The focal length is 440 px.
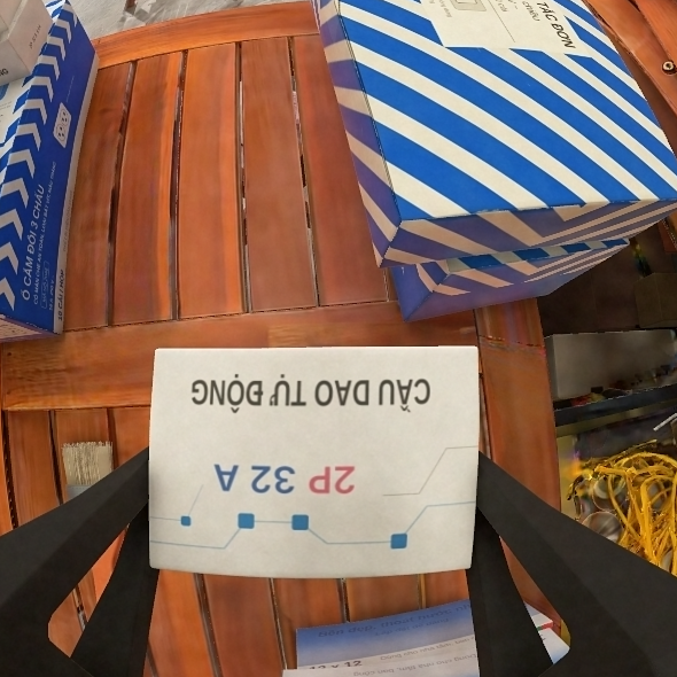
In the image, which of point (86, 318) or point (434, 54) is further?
point (86, 318)

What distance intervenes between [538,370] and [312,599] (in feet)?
0.625

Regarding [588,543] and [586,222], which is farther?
[586,222]

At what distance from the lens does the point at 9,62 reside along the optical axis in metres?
0.173

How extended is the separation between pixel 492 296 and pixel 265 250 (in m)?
0.133

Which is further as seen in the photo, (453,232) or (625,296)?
(625,296)

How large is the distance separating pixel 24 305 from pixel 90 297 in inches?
2.00

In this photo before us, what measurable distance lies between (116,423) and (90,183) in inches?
6.61

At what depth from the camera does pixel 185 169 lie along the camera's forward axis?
10.42 inches

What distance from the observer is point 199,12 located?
0.896 m

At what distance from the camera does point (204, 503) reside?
91 millimetres

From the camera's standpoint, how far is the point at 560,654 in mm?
142

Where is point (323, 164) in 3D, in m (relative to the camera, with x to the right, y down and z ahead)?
(-0.010, -0.112, 0.268)

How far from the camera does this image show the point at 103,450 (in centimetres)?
22.3

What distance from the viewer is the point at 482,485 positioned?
0.297 feet

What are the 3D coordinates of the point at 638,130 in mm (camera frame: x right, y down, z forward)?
(118, -80, 130)

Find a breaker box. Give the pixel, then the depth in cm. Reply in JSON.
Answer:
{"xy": [293, 493], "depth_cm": 9.2}

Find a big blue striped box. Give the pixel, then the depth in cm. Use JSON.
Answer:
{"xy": [446, 64], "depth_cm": 12.8}

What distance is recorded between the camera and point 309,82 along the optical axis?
0.280 meters
